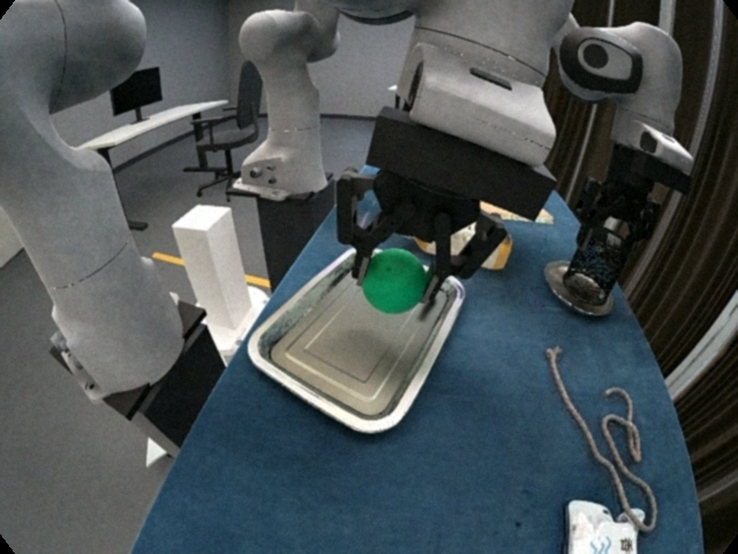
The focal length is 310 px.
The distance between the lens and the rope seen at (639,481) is 0.184 m.
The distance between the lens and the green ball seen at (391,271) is 0.261 m.
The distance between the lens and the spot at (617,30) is 0.203 m.
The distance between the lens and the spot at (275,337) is 0.332 m.
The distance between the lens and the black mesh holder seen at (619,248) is 0.340 m.
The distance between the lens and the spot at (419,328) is 0.364 m.
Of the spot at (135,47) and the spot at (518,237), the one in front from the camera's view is the spot at (135,47).
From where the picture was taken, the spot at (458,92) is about 0.103 m away.
